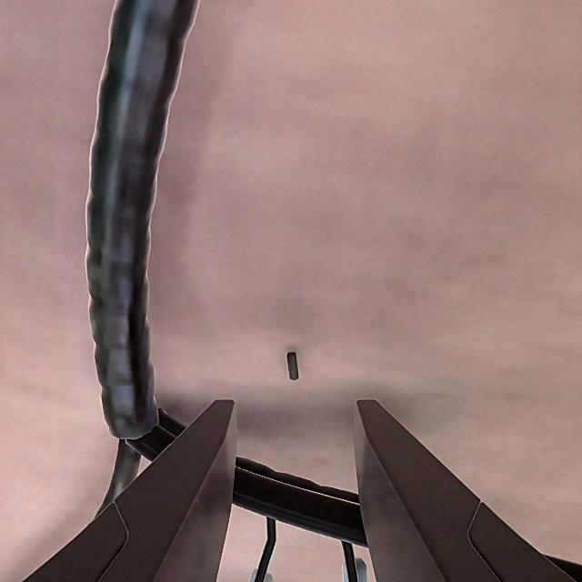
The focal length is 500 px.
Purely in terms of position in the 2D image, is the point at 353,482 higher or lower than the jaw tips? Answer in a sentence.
The point at 353,482 is lower in the 2D image.
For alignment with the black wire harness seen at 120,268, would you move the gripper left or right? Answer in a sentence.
In this image, the black wire harness seen at 120,268 sits on the gripper's left.
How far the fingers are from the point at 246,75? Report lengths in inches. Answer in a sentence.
The point at 246,75 sits 2.7 in from the gripper's fingertips.
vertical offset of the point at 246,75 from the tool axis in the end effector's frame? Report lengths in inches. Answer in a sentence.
The up/down offset of the point at 246,75 from the tool axis, in the gripper's own frame, is 2.6 in up.
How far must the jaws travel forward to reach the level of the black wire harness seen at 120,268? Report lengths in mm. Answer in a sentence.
The fingertips would come level with the black wire harness seen at 120,268 after a forward move of 6 mm.
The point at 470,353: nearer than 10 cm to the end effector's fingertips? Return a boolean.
true
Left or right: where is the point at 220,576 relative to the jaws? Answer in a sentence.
Relative to my fingers, the point at 220,576 is on my left.
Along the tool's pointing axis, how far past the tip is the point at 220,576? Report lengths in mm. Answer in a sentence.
The axial distance from the jaws to the point at 220,576 is 25 mm.
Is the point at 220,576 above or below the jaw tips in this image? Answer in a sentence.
The point at 220,576 appears below the jaw tips in the image.
